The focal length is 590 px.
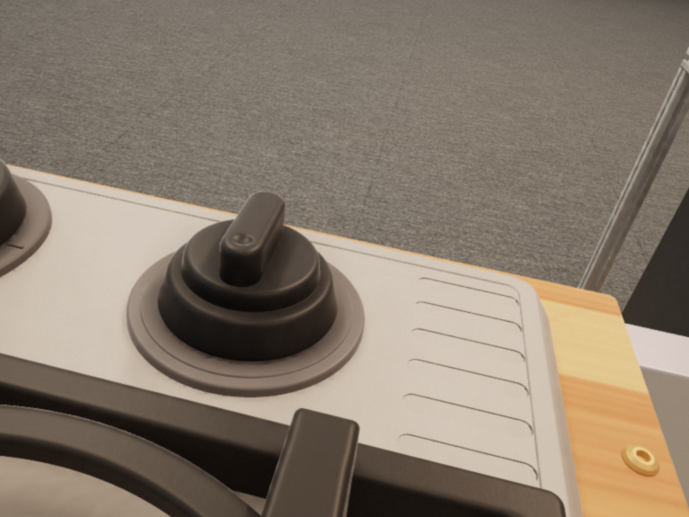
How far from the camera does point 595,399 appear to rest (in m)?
0.133

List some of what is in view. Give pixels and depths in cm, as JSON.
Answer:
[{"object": "knob", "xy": [286, 305], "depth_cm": 10.8}]

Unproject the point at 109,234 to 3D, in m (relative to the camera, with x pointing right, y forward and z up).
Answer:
(-0.055, 0.138, 0.006)

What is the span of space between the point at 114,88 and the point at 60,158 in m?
0.449

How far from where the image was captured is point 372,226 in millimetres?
1211

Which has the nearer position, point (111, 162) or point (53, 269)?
point (53, 269)

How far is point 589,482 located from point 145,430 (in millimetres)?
83

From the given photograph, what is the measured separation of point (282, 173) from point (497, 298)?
1239mm

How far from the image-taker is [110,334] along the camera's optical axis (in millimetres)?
111

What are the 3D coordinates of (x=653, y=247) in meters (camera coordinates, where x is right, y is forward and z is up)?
(0.671, 1.307, 0.023)

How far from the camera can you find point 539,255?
3.965 feet

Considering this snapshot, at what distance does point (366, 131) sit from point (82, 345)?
5.120 ft

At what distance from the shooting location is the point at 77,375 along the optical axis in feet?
0.292

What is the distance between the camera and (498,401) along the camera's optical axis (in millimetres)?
112

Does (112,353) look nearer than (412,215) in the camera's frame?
Yes

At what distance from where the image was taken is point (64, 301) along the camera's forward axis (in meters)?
0.117

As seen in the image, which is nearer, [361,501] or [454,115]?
[361,501]

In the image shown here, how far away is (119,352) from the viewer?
108 millimetres
